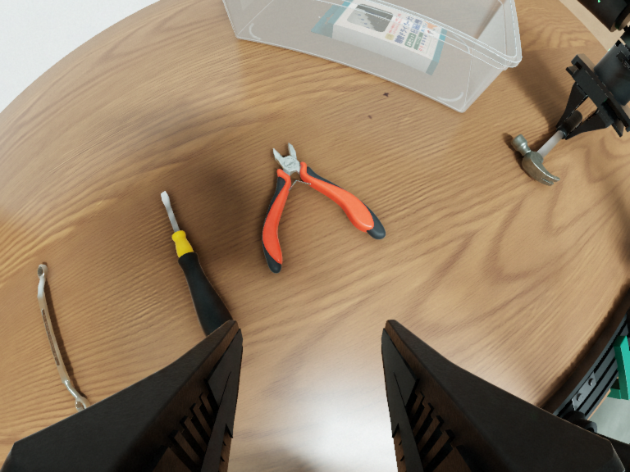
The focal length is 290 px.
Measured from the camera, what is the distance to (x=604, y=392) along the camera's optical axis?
0.586 feet

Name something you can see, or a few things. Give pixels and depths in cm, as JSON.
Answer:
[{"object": "silver wrench", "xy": [55, 349], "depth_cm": 18.9}, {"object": "pliers", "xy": [349, 205], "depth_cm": 22.7}, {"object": "hammer", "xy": [542, 176], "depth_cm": 24.0}]

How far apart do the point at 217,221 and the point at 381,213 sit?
13.8 centimetres

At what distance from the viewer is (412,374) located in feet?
0.201

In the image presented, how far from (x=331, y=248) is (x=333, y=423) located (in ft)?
0.473

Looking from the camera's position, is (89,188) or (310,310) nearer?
(310,310)

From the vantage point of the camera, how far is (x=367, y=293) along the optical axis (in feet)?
0.743

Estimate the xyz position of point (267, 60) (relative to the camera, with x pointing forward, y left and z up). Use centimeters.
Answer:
(28.2, 5.4, 19.7)

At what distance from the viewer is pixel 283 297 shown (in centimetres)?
22.4

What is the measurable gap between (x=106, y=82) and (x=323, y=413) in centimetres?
45.4

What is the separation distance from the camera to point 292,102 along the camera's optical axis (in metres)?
0.268

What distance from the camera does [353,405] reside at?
0.672ft

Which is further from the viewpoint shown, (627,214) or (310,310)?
(627,214)

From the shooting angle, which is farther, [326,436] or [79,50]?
[79,50]

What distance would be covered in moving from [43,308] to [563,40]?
924 mm

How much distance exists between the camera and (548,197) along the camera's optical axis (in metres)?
0.252

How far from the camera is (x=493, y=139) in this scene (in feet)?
0.871

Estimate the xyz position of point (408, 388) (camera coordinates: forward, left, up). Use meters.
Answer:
(0.062, -0.023, -0.037)
